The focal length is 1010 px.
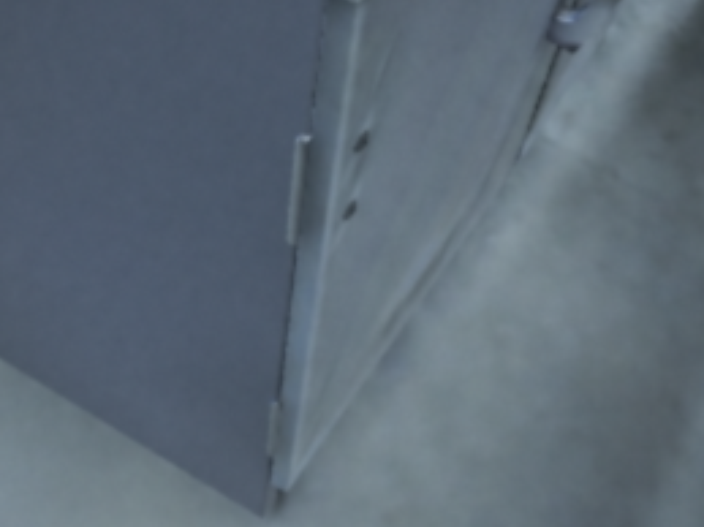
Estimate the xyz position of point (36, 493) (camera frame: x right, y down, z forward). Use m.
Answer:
(-0.155, 0.114, 0.531)

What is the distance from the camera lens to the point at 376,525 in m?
0.537

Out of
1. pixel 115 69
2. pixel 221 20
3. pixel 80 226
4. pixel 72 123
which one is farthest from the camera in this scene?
pixel 80 226

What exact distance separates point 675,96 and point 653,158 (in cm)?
7.5

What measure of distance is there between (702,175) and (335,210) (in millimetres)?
470

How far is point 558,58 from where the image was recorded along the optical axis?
56.8cm

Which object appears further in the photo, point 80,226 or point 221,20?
point 80,226

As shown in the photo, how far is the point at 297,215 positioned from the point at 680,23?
60.0 cm

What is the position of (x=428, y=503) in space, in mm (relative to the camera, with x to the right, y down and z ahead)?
(41, 129, 546)

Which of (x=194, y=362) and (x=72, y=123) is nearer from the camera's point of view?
(x=72, y=123)

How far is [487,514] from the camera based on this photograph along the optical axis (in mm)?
546

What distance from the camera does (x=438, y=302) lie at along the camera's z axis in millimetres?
623

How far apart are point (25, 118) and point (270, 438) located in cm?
16.8

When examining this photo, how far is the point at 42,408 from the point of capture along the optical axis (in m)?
0.558

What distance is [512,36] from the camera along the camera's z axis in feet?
1.402

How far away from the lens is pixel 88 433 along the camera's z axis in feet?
1.811

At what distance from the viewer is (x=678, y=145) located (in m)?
0.729

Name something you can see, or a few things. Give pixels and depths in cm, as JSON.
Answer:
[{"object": "grey cabinet door", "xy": [455, 93], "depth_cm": 39.0}]
